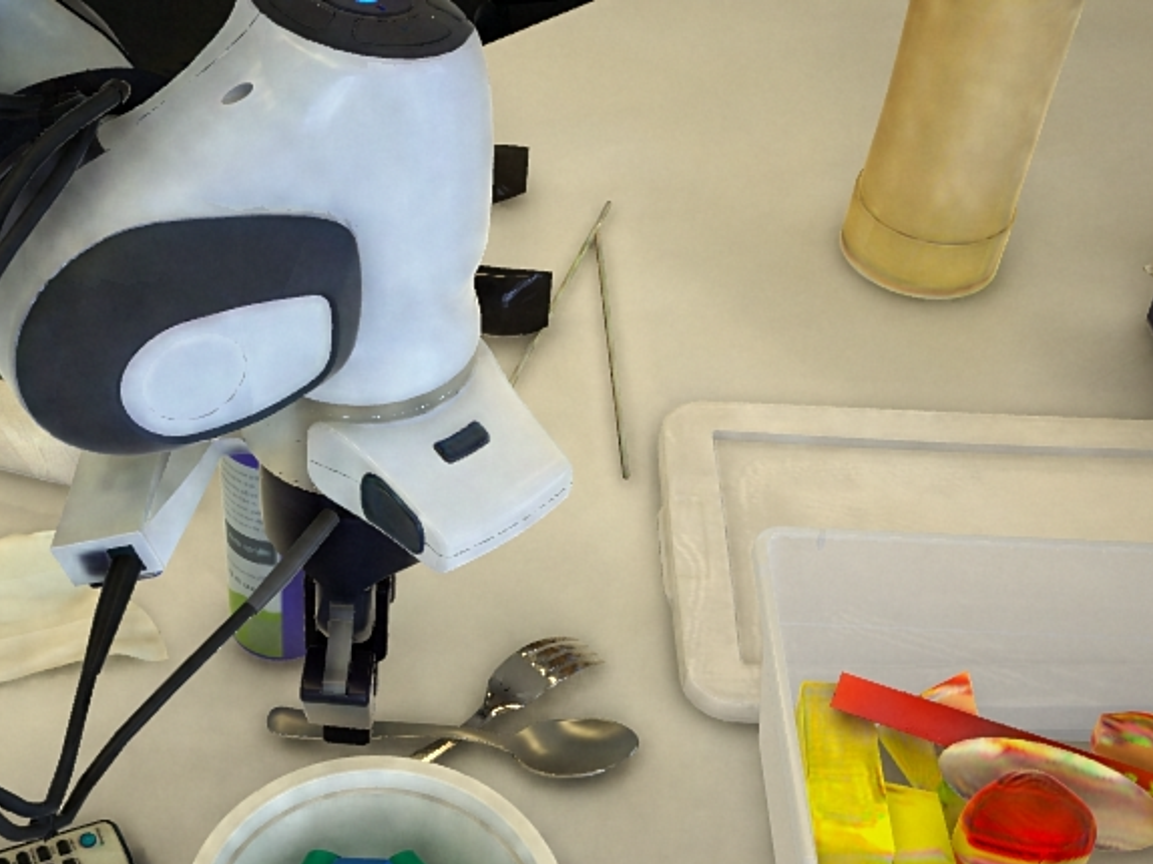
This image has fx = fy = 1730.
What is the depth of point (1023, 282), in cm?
109.4
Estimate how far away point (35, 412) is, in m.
0.527
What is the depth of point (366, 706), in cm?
68.1
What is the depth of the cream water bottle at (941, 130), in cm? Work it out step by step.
Physical size ≈ 9.1 cm
Opposite edges: (882, 111), (1030, 159)
Size in the image = √((1030 - 882)² + (159 - 111)²) = 156 px
Depth = focal length × physical size / size in the image = 1730 × 9.1 / 156 = 100.9 cm
